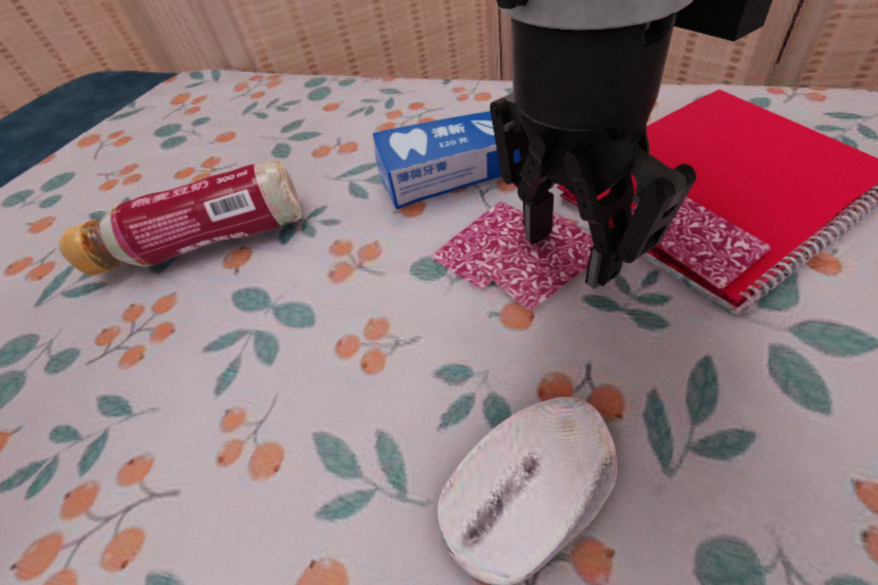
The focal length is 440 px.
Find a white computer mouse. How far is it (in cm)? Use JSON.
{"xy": [543, 507], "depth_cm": 20.1}
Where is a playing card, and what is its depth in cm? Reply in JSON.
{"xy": [511, 266], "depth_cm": 33.4}
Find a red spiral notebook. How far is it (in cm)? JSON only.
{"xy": [731, 139], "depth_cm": 38.8}
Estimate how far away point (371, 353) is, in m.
0.30
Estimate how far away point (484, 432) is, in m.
0.26
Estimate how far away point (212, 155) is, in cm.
49.9
